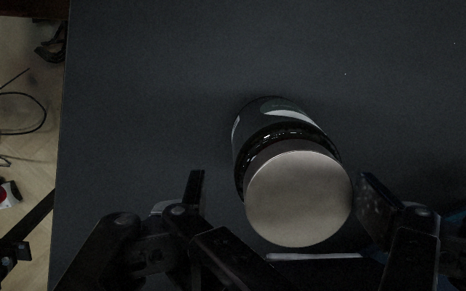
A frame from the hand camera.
Tell me the sideways offset of point (83, 208) relative to the end effector. (in m) Positive means right. -0.154
Tell me the sideways offset of point (62, 146) relative to the end effector. (in m) Count right as positive. -0.162
Tell me the sideways offset of point (378, 93) relative to the end effector. (in m) Count right as positive. 0.096
how far ahead along the gripper direction is point (62, 146)
(in m) 0.103
Check the wrist cam and decide if the hand goes up or down to aim at point (378, 93). up
What's the camera's distance to point (83, 208), in m? 0.293
Would a 0.072 m advance of the TCP along its approach vector fall short of point (378, 93)? Yes.
